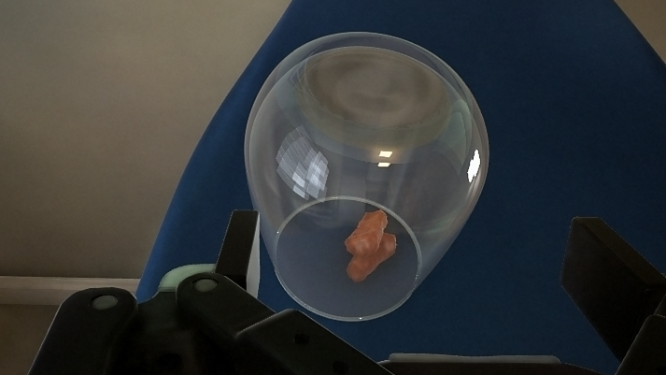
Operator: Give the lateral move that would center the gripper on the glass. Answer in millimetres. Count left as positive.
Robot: 19
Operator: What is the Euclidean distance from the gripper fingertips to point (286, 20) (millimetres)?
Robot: 264
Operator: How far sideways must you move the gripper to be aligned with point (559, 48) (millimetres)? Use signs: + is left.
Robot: -137
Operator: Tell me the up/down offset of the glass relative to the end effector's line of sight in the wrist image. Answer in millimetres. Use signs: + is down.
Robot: -20
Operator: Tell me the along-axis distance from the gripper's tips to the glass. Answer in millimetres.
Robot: 11
